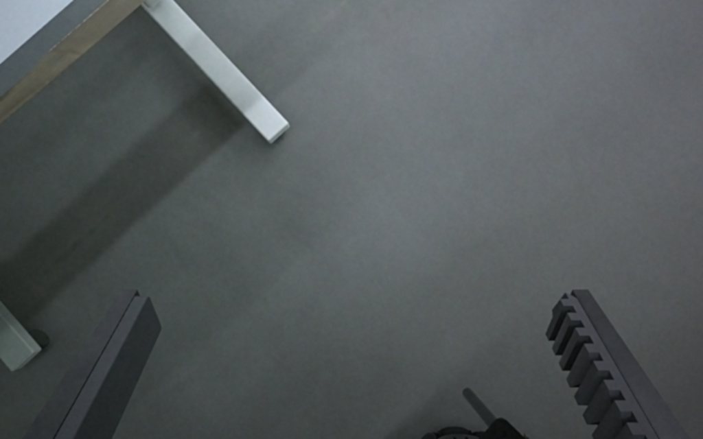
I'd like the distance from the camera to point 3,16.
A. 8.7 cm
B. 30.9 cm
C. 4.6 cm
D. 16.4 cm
B. 30.9 cm

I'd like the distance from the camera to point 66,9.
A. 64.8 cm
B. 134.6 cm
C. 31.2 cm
C. 31.2 cm

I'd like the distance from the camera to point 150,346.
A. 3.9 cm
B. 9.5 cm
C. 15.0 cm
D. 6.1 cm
B. 9.5 cm

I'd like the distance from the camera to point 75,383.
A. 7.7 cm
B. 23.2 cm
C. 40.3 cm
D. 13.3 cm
A. 7.7 cm

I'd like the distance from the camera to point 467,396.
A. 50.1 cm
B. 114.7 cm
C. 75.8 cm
C. 75.8 cm

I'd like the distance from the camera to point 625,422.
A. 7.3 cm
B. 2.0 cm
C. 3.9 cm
A. 7.3 cm

